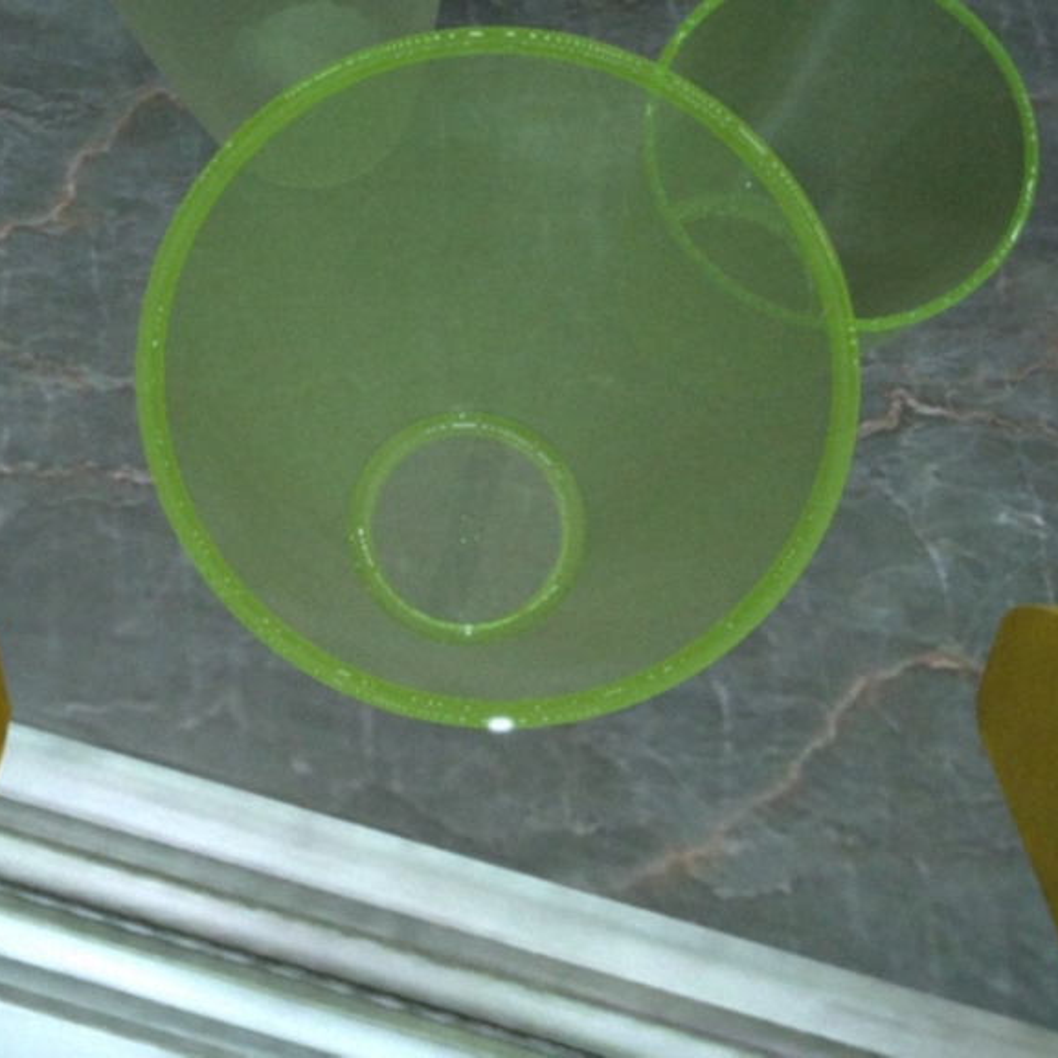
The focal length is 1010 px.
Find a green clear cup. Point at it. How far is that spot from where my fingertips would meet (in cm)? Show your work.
Where the fingertips would meet: pixel (487, 661), depth ≈ 9.7 cm
Green clear cup: pixel (469, 283), depth ≈ 18.7 cm
Ahead = object depth - fingertip depth = 18.7 - 9.7 = 9.0 cm
Right of the fingertips ≈ -0.1 cm
Down from the fingertips ≈ -5.8 cm
Distance = sqrt(ahead^2 + right^2 + down^2) = sqrt(9.0^2 + (-0.1)^2 + (-5.8)^2) = 10.7 cm
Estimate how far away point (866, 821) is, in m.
0.247
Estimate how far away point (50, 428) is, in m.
0.257
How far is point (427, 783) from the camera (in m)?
0.246
